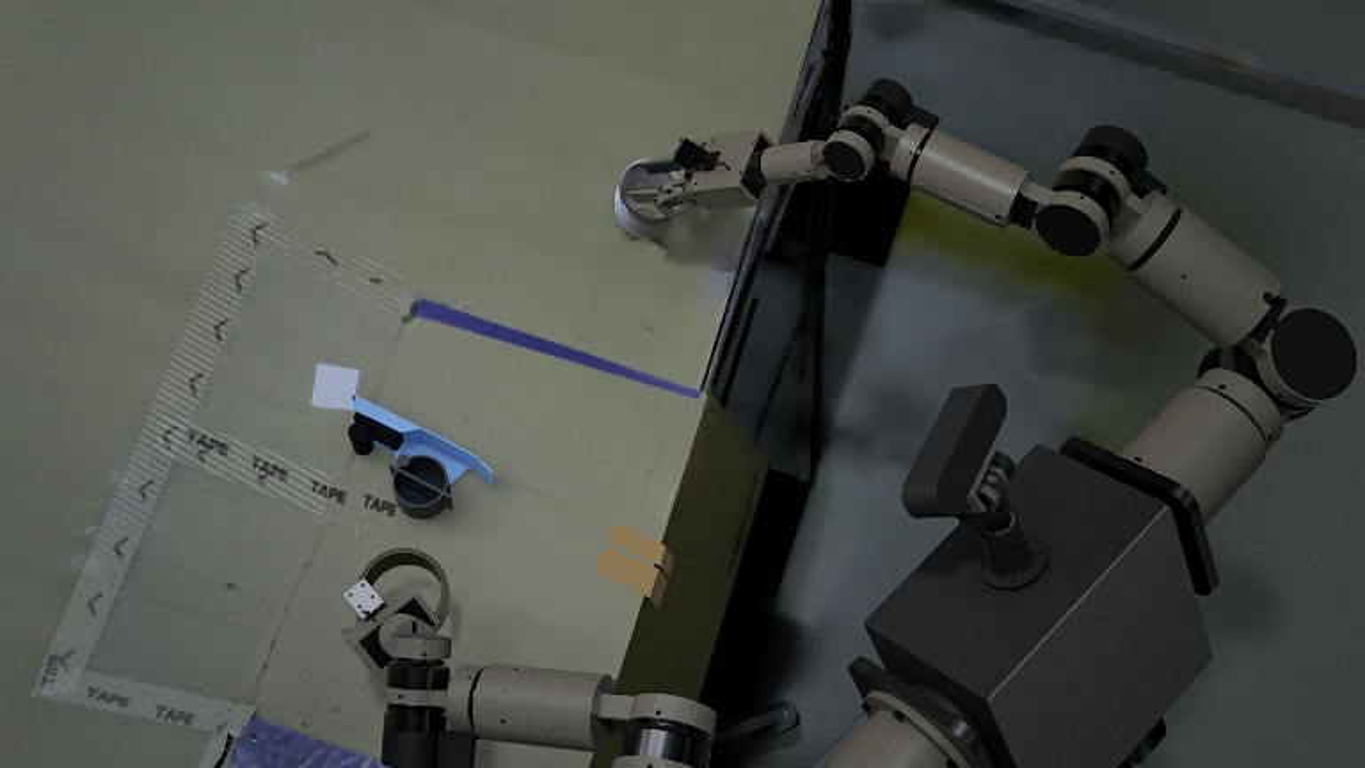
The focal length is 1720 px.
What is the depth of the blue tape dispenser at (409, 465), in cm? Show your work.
Physical span ≈ 9.0 cm
Opposite edges: (394, 497), (428, 430)
Span in pixels = sqrt((428 - 394)^2 + (497 - 430)^2) = 75 px
Distance from the camera = focal length * physical span / span in pixels = 1720 * 9.0 / 75 = 206.4 cm
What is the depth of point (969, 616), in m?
1.742
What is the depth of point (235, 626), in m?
2.001
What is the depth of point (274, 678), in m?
1.980
